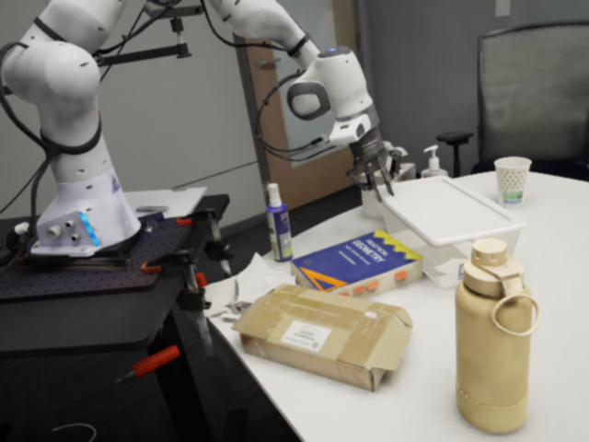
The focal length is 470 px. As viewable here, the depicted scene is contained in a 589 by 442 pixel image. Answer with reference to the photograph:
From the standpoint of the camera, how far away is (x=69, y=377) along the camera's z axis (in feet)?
6.687

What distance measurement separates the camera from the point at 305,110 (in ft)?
3.340

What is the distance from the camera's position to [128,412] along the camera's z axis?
178.7cm

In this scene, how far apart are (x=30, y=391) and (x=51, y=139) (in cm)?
156.8

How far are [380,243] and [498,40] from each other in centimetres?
143.9

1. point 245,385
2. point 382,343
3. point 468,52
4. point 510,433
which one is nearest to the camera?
point 510,433

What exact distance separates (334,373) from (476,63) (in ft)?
7.885

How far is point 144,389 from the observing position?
1.895 meters

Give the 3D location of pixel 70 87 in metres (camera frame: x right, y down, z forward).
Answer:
(-0.373, -0.221, 0.786)

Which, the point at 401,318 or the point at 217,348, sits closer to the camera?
the point at 401,318

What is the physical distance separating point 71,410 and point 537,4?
2734mm

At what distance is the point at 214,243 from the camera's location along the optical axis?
109.5cm

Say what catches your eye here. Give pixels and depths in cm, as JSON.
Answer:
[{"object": "white box lid", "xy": [444, 203], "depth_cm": 104.4}, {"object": "yellow bottle", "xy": [479, 377], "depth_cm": 60.6}, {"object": "paper cup without lid", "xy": [510, 169], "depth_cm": 119.4}, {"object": "crumpled plastic bag", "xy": [256, 288], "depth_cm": 104.7}, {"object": "brown cardboard box", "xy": [363, 355], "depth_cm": 74.0}, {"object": "blue book", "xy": [370, 259], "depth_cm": 102.3}]

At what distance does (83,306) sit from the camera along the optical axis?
85.0 cm

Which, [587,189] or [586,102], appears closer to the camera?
[587,189]

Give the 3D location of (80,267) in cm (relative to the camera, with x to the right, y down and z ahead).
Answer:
(-42.9, 9.3, 94.7)

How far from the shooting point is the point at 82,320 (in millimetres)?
806

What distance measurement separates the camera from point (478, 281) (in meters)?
0.564
